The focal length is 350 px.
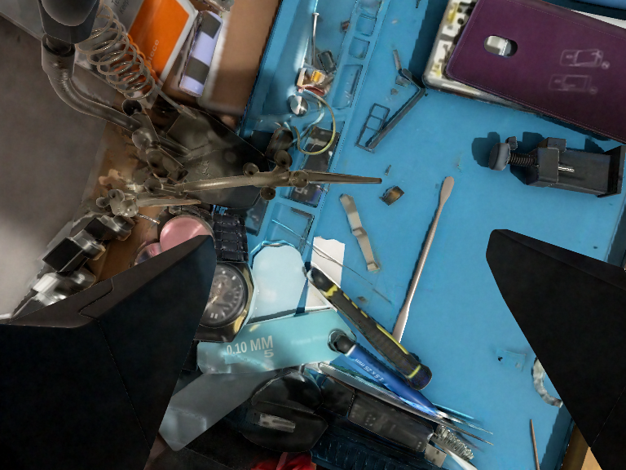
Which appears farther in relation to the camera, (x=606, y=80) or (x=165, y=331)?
(x=606, y=80)

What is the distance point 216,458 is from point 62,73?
29.2 cm

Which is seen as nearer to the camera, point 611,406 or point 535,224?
point 611,406

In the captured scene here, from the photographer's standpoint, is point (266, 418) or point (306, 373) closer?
point (266, 418)

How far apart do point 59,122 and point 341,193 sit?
207mm

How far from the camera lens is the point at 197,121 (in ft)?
0.879

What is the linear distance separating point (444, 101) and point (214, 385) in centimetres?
28.5

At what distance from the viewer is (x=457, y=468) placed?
10.23 inches

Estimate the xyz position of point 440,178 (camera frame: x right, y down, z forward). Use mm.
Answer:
(100, -44, 272)

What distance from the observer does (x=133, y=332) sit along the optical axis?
69 millimetres

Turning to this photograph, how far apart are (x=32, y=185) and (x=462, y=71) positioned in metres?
0.314

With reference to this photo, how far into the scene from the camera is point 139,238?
0.928ft

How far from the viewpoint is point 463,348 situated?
26.4 cm

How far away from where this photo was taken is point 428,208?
0.894 ft

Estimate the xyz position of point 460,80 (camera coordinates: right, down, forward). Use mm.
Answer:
(109, -114, 257)

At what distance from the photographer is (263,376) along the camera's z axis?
10.64 inches

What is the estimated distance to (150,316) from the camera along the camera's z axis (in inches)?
2.94

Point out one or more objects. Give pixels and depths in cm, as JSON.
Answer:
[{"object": "teal card", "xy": [274, 334], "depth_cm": 27.3}]
